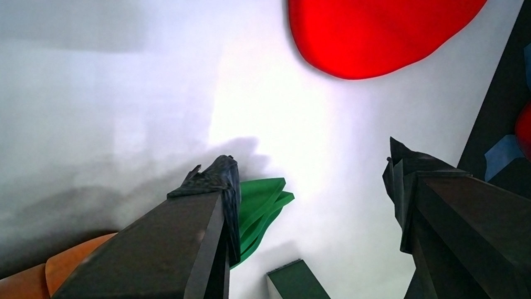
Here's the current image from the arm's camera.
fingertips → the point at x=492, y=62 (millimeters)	150
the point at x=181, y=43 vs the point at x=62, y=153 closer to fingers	point at x=181, y=43
